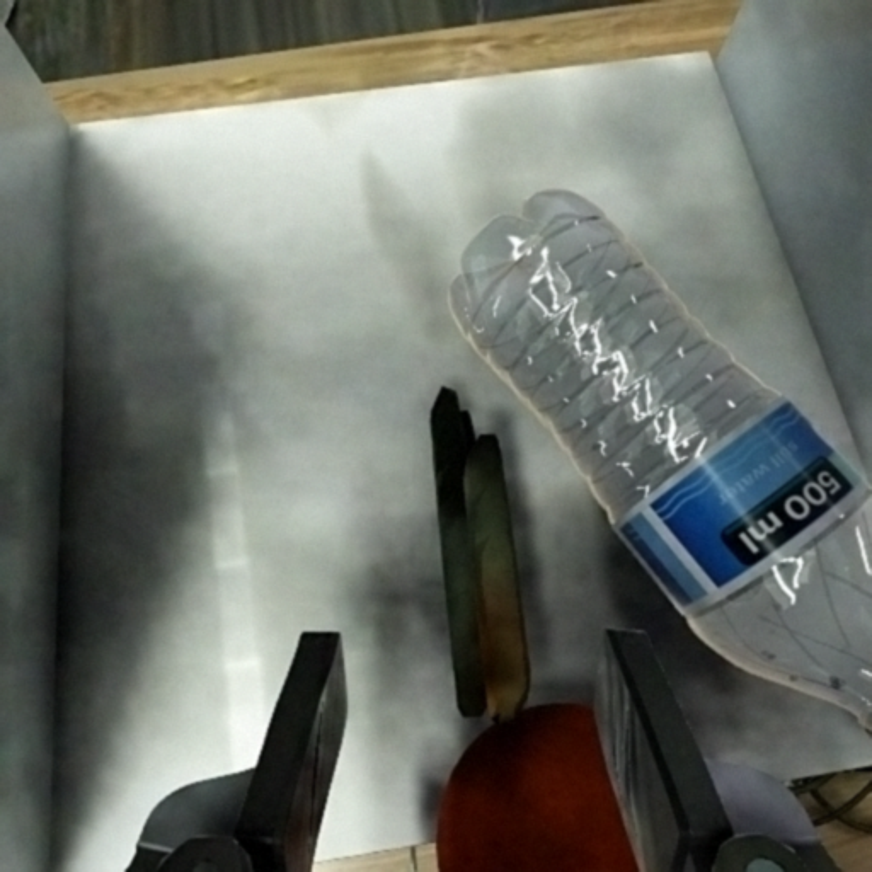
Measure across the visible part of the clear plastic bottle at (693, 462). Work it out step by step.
True size ≈ 6.1 cm
Opposite edges: (618, 535), (772, 389)
Apparent size = √((772 − 618)² + (535 − 389)²) = 212 px
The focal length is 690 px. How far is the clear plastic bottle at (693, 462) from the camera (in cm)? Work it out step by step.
Distance = focal length × true size ÷ apparent size = 690 × 6.1 ÷ 212 = 19.9 cm
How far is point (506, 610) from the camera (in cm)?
18.2
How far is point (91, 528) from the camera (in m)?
0.244
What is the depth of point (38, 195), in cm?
26.4
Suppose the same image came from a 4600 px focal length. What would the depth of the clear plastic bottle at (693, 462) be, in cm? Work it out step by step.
Distance = focal length × true size ÷ apparent size = 4600 × 6.1 ÷ 212 = 132.4 cm
